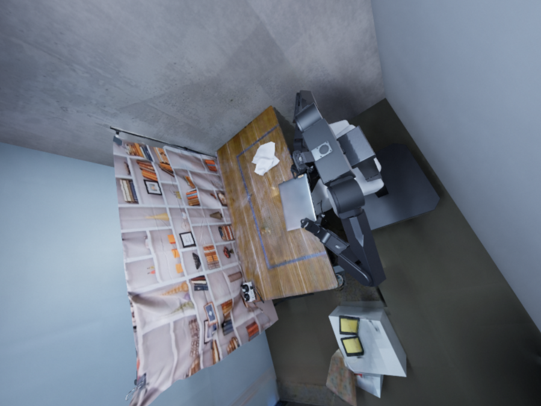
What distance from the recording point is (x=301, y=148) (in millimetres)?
1211

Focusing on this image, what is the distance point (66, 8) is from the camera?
0.82 metres

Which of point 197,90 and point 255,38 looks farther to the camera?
point 197,90

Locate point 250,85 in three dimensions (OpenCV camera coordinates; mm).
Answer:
(-162, -863, 1439)

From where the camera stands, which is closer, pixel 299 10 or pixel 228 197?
pixel 299 10

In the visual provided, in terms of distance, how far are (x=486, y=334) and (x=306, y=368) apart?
60.86 inches

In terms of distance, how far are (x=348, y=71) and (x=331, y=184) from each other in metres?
1.30

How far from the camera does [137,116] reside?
4.531 feet

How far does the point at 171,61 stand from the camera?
3.734 feet

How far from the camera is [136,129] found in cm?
147.7

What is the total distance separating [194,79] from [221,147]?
2.360ft

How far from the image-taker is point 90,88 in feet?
3.68

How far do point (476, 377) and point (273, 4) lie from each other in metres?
2.73

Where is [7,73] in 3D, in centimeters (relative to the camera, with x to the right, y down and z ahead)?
(-139.2, -68.1, 93.8)

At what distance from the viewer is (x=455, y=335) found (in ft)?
5.00

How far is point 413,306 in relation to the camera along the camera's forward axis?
167.3cm

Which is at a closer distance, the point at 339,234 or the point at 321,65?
the point at 321,65
